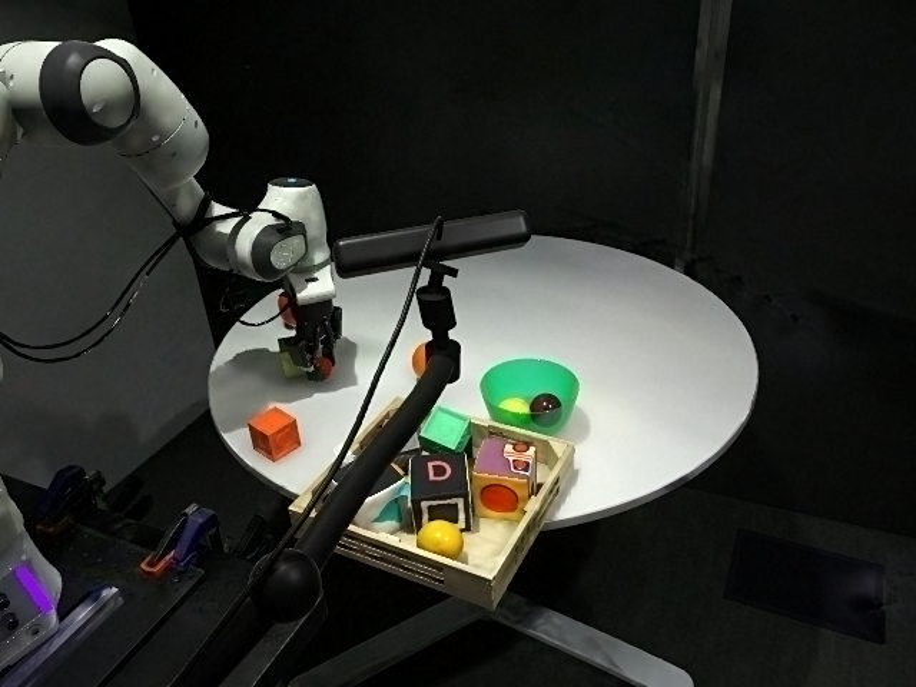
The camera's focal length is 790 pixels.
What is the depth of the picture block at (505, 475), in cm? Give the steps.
Physical size ~ 10.4 cm
Endpoints: (500, 519), (509, 442)
Apparent size = sqrt((509 - 500)**2 + (519 - 442)**2) = 78 px
Depth = focal length * physical size / apparent size = 790 * 10.4 / 78 = 105.3 cm
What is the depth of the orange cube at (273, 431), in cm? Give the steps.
Physical size ~ 7.4 cm
Endpoints: (263, 413), (287, 455)
Apparent size = sqrt((287 - 263)**2 + (455 - 413)**2) = 48 px
Depth = focal length * physical size / apparent size = 790 * 7.4 / 48 = 121.8 cm
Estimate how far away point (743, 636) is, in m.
1.783
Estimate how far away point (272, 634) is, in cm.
90.2
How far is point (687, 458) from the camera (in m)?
1.178
